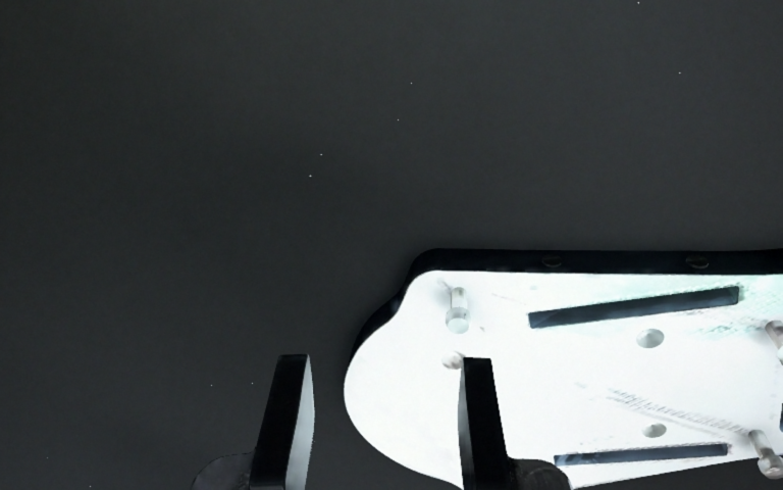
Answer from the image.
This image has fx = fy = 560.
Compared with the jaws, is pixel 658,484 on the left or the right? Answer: From the hand's current position, pixel 658,484 is to the right.
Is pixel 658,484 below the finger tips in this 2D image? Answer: Yes.
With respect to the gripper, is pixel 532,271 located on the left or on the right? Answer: Pixel 532,271 is positioned to the gripper's right.
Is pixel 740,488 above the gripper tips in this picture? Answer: No.
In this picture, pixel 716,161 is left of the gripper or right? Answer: The side of the gripper that pixel 716,161 is on is the right.
